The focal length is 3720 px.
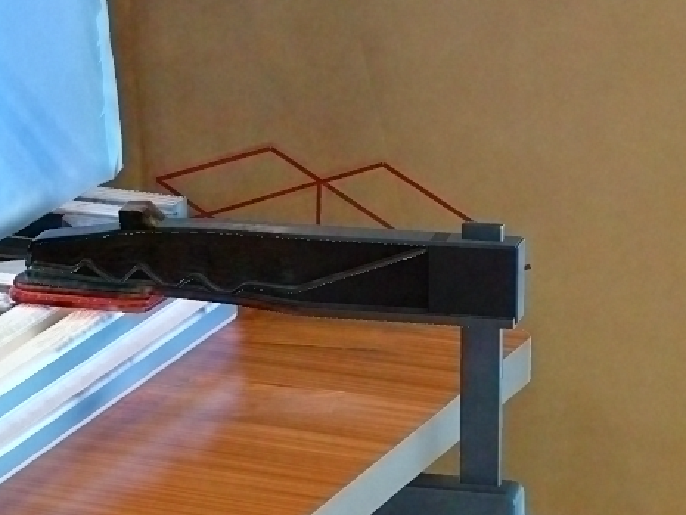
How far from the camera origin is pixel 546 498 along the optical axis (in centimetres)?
159.1

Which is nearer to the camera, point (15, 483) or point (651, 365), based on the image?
point (15, 483)

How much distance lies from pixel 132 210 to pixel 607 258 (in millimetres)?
231

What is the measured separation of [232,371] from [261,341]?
0.128 ft

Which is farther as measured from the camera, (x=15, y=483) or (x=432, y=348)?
(x=432, y=348)

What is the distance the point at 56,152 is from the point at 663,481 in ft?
0.95

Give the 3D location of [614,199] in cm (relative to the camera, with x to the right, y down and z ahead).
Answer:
(11.2, -2.4, 154.0)

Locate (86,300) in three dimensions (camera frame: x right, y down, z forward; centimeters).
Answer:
(-9.9, 1.6, 142.7)

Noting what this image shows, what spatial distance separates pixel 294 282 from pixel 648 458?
0.730 ft

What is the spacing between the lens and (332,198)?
62.73 inches

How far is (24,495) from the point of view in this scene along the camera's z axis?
4.414 feet

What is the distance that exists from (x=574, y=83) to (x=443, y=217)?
0.284 ft

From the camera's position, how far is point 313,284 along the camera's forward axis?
141.0cm

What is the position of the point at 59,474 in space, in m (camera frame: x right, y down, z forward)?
(-0.104, 0.080, 1.366)

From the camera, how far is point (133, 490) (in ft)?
4.43

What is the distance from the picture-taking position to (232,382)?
146.5 cm

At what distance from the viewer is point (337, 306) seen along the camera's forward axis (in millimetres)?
1412

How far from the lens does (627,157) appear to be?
1.53 meters

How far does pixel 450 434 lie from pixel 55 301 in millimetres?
162

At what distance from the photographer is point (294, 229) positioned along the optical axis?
1412 mm

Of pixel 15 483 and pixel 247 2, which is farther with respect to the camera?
pixel 247 2
